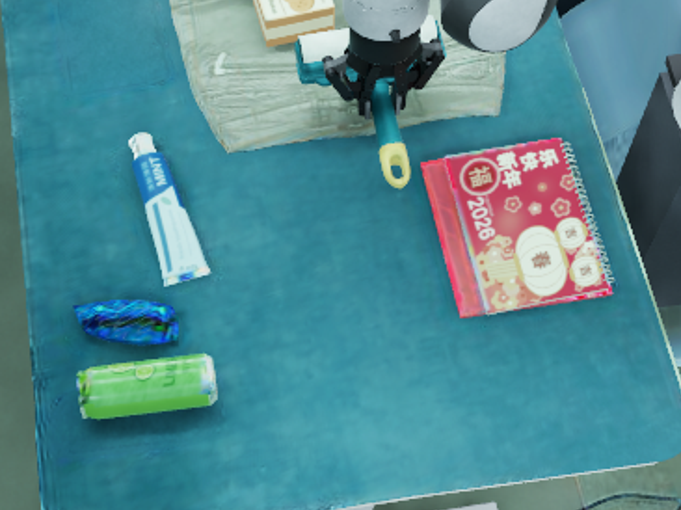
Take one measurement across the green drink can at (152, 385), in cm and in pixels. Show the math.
Real span ≈ 14.9 cm
Edge pixels: (78, 395), (215, 378)
Span in the image = √((215 - 78)² + (395 - 378)²) = 138 px
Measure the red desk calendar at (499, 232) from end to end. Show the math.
Real span ≈ 18.2 cm
Edge pixels: (443, 247), (591, 209)
Span in the image = √((591 - 443)² + (247 - 209)²) = 153 px
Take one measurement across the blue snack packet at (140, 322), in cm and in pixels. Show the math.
Real span ≈ 11.2 cm
Edge pixels: (80, 322), (178, 322)
Span in the image = 178 - 80 = 98 px
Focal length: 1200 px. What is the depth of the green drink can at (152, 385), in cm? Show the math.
Distance = focal length · real span / span in the image = 1200 · 14.9 / 138 = 129.6 cm
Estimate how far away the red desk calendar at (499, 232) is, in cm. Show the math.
Distance = focal length · real span / span in the image = 1200 · 18.2 / 153 = 142.7 cm
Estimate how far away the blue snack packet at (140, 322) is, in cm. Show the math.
Distance = focal length · real span / span in the image = 1200 · 11.2 / 98 = 137.1 cm
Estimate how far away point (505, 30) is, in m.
1.077
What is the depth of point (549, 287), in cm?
136.1
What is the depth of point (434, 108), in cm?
147.9
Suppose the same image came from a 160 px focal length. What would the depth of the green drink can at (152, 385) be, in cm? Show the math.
Distance = focal length · real span / span in the image = 160 · 14.9 / 138 = 17.3 cm
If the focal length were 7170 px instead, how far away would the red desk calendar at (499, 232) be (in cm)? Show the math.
Distance = focal length · real span / span in the image = 7170 · 18.2 / 153 = 852.9 cm
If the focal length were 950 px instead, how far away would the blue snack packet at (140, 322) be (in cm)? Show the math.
Distance = focal length · real span / span in the image = 950 · 11.2 / 98 = 108.6 cm
